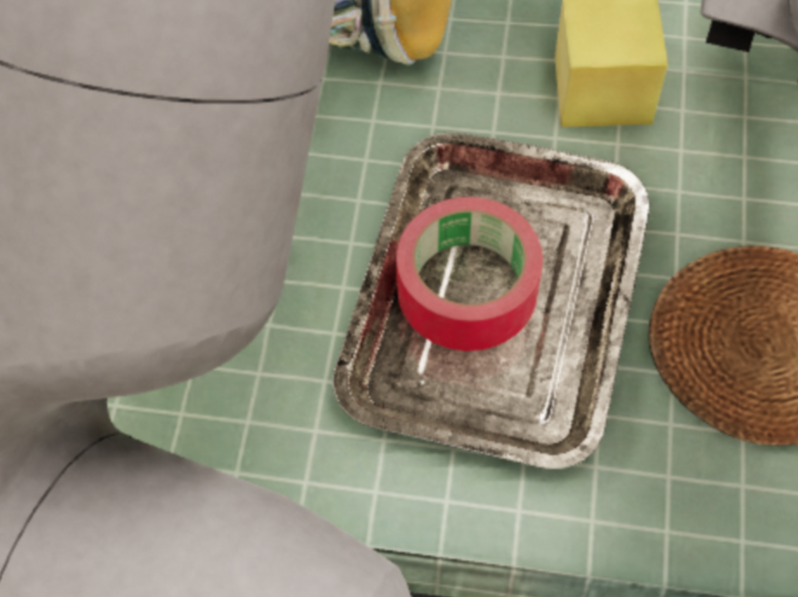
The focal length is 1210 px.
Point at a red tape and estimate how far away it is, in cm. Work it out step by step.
Position in the image: (461, 213)
Opposite edges: (469, 197), (469, 350)
Apparent size = 350 - 197 = 153 px
Actual size ~ 11.0 cm
Distance = focal length * actual size / apparent size = 1210 * 11.0 / 153 = 87.0 cm
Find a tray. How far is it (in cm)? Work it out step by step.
Position in the image: (556, 400)
Opposite edges: (367, 268), (626, 325)
Apparent size = sqrt((626 - 367)**2 + (325 - 268)**2) = 265 px
Actual size ~ 18.7 cm
Distance = focal length * actual size / apparent size = 1210 * 18.7 / 265 = 85.4 cm
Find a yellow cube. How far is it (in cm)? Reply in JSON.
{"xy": [601, 47], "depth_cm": 89.2}
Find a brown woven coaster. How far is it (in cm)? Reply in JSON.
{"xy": [785, 369], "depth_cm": 82.9}
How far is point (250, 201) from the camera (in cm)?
32.6
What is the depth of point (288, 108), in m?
0.32
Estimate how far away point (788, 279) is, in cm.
86.3
